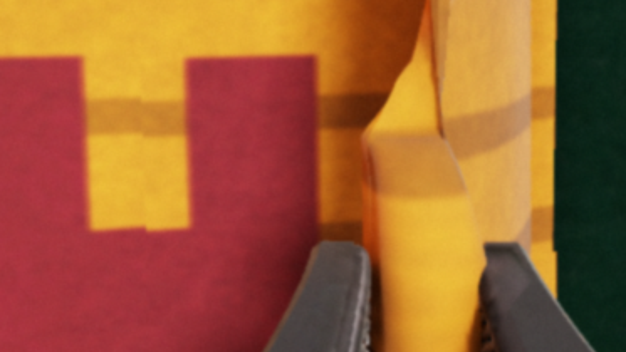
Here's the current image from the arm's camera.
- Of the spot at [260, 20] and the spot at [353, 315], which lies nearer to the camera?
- The spot at [353, 315] is closer.
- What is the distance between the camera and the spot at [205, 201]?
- Roughly 7.5in.
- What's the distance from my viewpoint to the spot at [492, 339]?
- 4.0in from the camera.
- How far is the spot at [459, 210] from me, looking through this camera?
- 4.4in from the camera.
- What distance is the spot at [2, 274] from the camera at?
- About 7.2in.
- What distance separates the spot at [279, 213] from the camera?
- The spot at [279, 213] sits about 7.6in away.
